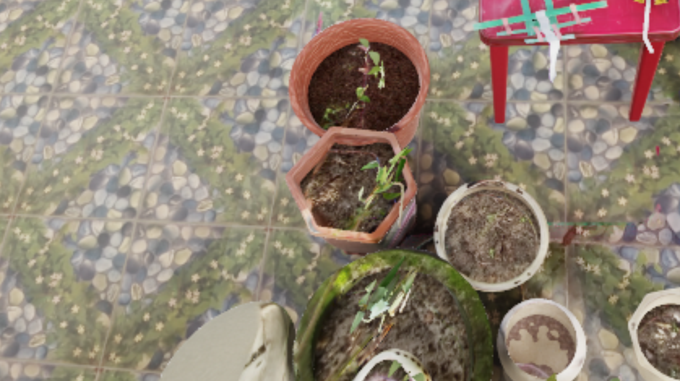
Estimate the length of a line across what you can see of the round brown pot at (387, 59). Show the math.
True size ≈ 37.2 cm
Edges: (290, 69), (428, 88)
Size in pixels = √((428 − 290)² + (88 − 69)²) = 139 px
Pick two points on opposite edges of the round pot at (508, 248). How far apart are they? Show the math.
True size ≈ 27.2 cm
Edges: (450, 194), (535, 271)
Size in pixels = √((535 − 450)² + (271 − 194)²) = 115 px
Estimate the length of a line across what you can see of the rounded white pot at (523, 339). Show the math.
True size ≈ 19.8 cm
Edges: (498, 348), (585, 337)
Size in pixels = √((585 − 498)² + (348 − 337)²) = 88 px
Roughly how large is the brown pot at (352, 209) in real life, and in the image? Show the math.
True size ≈ 30.0 cm
Edges: (290, 191), (417, 191)
Size in pixels = 417 − 290 = 127 px
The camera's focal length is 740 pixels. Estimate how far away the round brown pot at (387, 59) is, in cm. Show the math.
Depth = focal length × true size / size in pixels = 740 × 37.2 / 139 = 198.0 cm
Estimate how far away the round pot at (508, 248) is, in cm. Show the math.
Depth = focal length × true size / size in pixels = 740 × 27.2 / 115 = 175.0 cm
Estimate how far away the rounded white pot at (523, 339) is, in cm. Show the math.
Depth = focal length × true size / size in pixels = 740 × 19.8 / 88 = 166.5 cm
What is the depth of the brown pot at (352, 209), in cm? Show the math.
Depth = focal length × true size / size in pixels = 740 × 30.0 / 127 = 174.8 cm
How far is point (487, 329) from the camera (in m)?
1.575
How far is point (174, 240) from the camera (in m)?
2.072
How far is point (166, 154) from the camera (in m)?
2.199
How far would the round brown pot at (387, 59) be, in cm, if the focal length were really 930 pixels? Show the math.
Depth = focal length × true size / size in pixels = 930 × 37.2 / 139 = 248.9 cm
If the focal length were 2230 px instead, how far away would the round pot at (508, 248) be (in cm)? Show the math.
Depth = focal length × true size / size in pixels = 2230 × 27.2 / 115 = 527.4 cm
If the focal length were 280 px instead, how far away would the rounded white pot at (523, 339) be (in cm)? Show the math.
Depth = focal length × true size / size in pixels = 280 × 19.8 / 88 = 63.0 cm
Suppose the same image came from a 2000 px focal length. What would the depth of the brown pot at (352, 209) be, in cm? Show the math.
Depth = focal length × true size / size in pixels = 2000 × 30.0 / 127 = 472.4 cm
